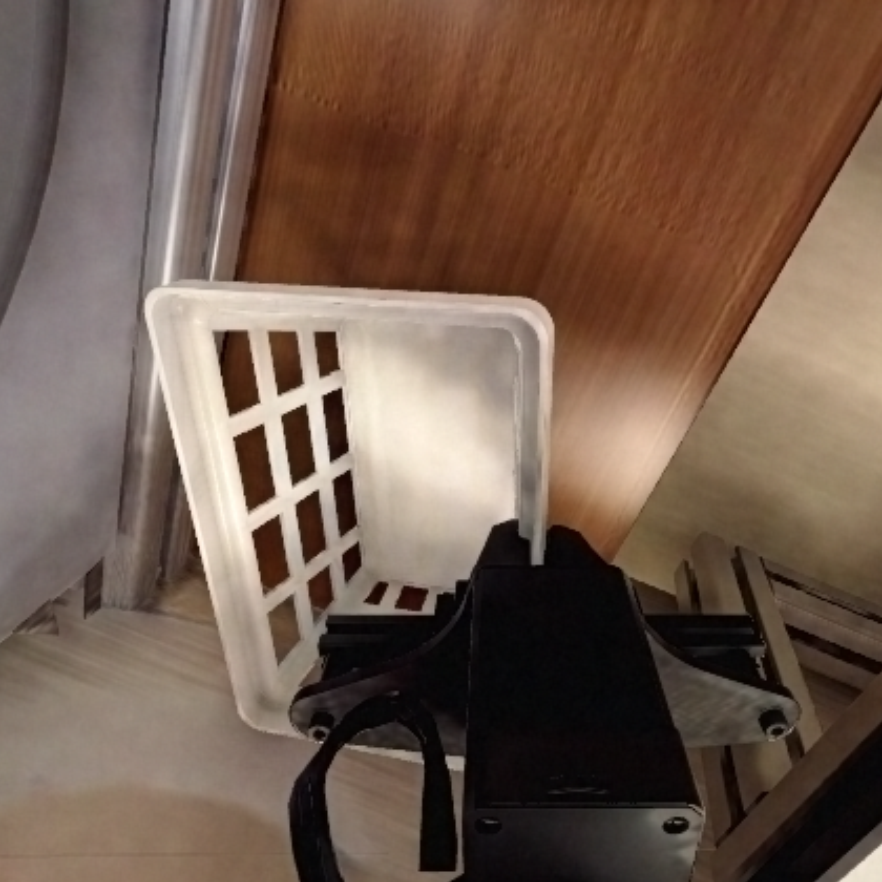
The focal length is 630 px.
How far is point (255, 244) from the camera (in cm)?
22.5
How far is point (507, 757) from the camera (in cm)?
7.8
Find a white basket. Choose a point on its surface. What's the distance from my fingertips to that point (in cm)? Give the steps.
Where the fingertips would meet: at (529, 541), depth ≈ 18.6 cm
White basket: at (458, 446), depth ≈ 22.3 cm
Ahead = object depth − fingertip depth = 22.3 − 18.6 = 3.7 cm
Right of the fingertips ≈ -2.3 cm
Down from the fingertips ≈ -2.8 cm
Straight-line distance = √(ahead² + right² + down²) = √(3.7² + (-2.3)² + (-2.8)²) = 5.2 cm
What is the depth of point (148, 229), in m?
0.189
